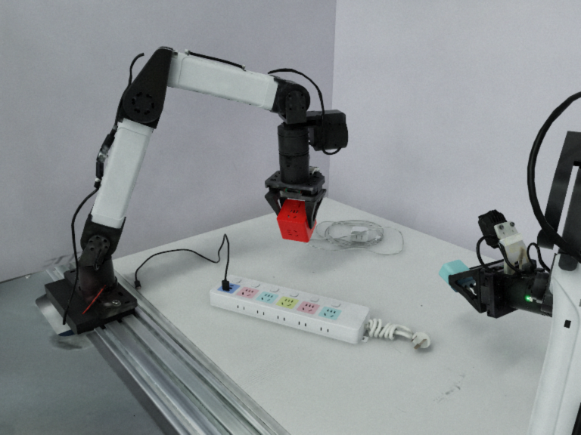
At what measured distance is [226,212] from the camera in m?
1.29

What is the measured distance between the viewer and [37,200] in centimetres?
98.3

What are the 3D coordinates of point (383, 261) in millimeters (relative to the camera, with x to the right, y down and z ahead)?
(216, 102, 1108)

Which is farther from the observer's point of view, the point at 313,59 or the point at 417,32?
the point at 313,59

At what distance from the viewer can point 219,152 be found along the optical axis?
48.21 inches

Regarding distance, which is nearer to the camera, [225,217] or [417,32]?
[417,32]

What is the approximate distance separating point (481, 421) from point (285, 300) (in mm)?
382

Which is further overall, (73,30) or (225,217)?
(225,217)

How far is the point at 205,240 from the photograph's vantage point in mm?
1211

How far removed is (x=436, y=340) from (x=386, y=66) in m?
0.75

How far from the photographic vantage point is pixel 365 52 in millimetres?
1306

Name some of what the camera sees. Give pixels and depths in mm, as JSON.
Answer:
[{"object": "white power strip", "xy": [252, 295], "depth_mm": 907}, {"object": "blue plug", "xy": [461, 266], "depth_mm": 778}, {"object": "red cube plug adapter", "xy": [299, 227], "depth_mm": 934}]

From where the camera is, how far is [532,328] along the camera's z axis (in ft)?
2.84

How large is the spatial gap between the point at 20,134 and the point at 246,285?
52.8 centimetres

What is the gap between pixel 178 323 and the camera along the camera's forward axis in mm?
874

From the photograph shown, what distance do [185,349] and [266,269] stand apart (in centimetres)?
28.9

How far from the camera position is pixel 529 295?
2.105 ft

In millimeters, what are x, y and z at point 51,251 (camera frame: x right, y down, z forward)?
(-515, 74, 1032)
